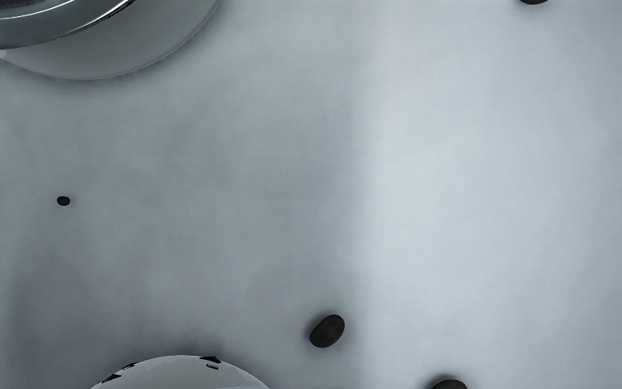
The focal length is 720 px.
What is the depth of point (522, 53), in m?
0.22
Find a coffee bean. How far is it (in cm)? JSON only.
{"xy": [335, 329], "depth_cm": 21.1}
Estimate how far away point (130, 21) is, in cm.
16.8
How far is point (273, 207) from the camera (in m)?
0.22
